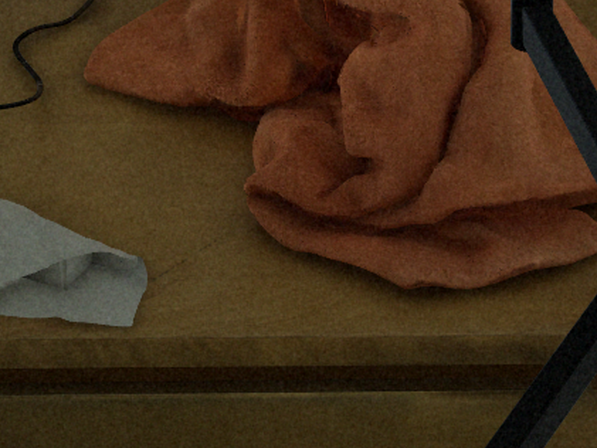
Q1. How far would I have to move to get from the spot at pixel <40, 406> to the spot at pixel <562, 146> in a straight line (m)?
A1. 0.38

Q2. What is the distance between the camera and the spot at pixel <562, 146> (m)?
A2. 2.60

Q3. Guess how far the spot at pixel <285, 271> is from the lens. (in m)
A3. 2.59

Q4. From the spot at pixel <285, 271>, how far is the spot at pixel <350, 331> (m)?
A4. 0.08

